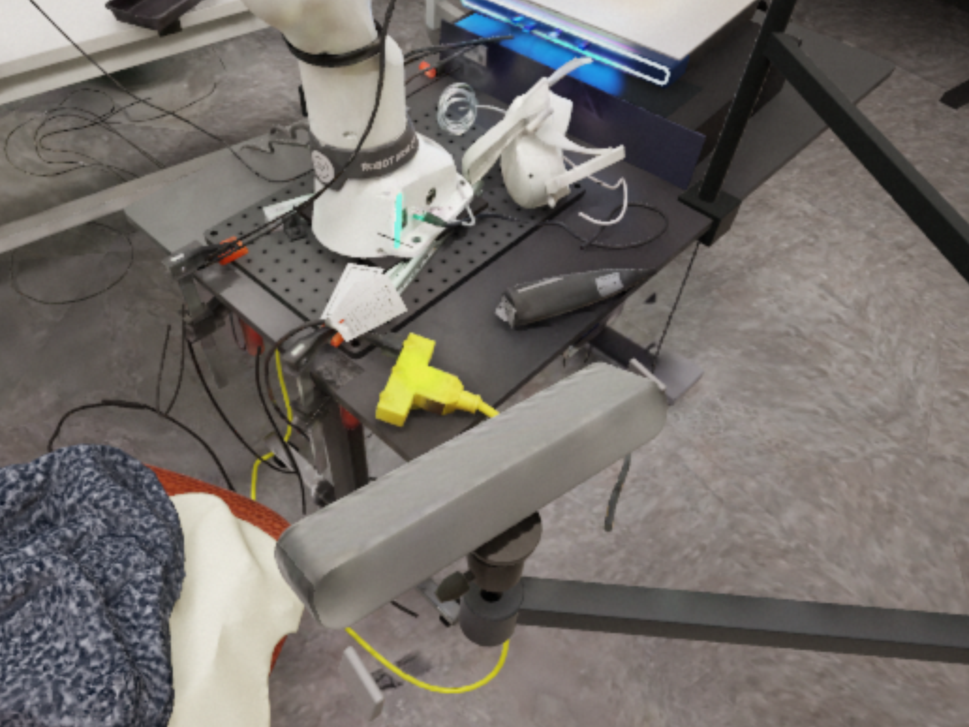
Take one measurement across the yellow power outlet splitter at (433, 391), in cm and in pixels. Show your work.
Physical size ≈ 9.9 cm
Edge pixels: (392, 373), (474, 410)
Size in pixels = √((474 − 392)² + (410 − 373)²) = 90 px
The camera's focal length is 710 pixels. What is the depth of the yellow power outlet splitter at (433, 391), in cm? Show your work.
Depth = focal length × physical size / size in pixels = 710 × 9.9 / 90 = 78.1 cm
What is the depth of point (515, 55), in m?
1.10
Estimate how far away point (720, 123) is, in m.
1.05
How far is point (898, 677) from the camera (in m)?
1.39
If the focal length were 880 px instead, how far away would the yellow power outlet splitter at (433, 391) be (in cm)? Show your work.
Depth = focal length × physical size / size in pixels = 880 × 9.9 / 90 = 96.8 cm
